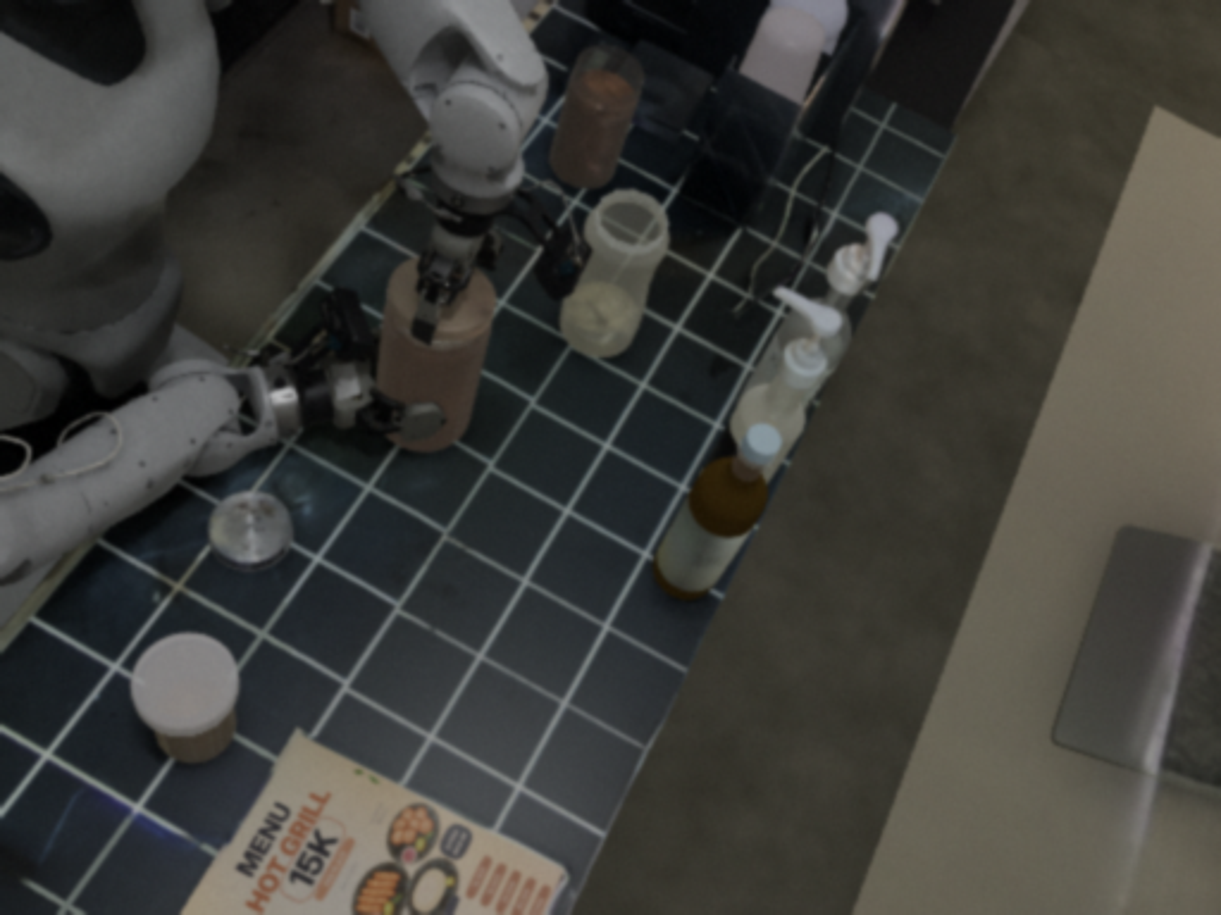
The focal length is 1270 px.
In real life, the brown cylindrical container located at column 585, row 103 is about 0.18 m long.
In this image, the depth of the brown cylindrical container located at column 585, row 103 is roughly 1.52 m.
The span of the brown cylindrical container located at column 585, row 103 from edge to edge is 0.09 m.
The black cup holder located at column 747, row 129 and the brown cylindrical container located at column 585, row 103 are 0.20 m apart.
